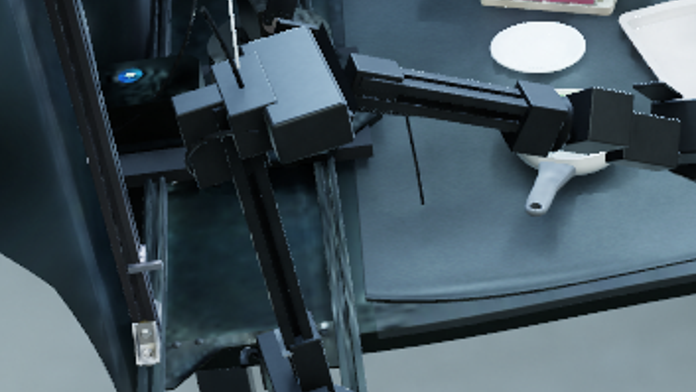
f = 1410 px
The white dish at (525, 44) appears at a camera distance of 153 cm.
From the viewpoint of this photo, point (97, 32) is 145 cm away.
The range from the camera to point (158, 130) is 141 cm.
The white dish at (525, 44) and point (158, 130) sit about 41 cm from each other.
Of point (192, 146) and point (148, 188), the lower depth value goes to point (192, 146).
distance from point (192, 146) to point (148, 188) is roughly 57 cm
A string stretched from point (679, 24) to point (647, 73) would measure 10 cm.
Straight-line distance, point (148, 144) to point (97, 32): 14 cm.
